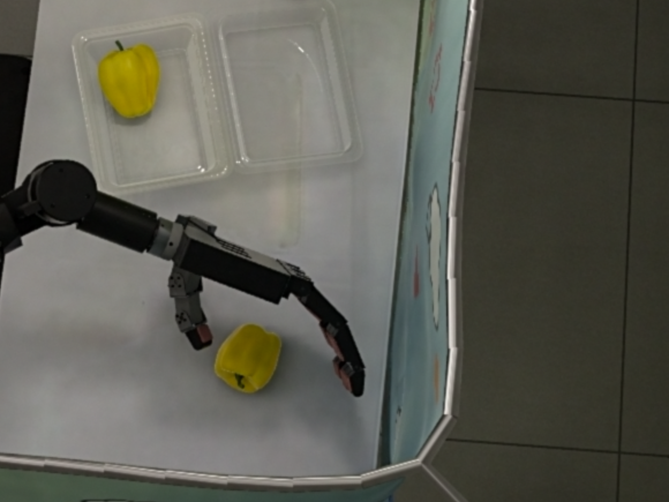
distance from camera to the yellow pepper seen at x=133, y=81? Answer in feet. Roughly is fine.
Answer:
roughly 9ft
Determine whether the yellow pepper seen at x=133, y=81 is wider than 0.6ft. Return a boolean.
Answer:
false
